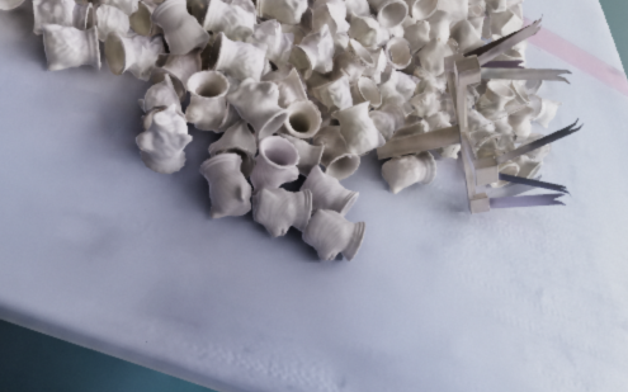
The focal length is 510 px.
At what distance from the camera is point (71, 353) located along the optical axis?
0.60 m

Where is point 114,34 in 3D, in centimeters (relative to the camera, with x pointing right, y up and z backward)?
(-12.0, 9.3, -31.1)

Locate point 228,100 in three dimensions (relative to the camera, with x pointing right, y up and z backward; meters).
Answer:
(-0.051, 0.054, -0.305)

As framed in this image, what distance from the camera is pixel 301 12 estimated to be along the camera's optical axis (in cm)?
37.2

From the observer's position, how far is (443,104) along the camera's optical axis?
41.1 cm

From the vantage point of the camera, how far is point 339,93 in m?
0.35

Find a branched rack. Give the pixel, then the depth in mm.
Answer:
(457, 70), 318 mm

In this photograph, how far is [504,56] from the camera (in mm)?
444

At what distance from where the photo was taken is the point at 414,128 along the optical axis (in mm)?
373

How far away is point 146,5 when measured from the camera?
0.33 meters

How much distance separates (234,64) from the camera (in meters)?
0.32

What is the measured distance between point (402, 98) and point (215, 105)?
15.4 cm
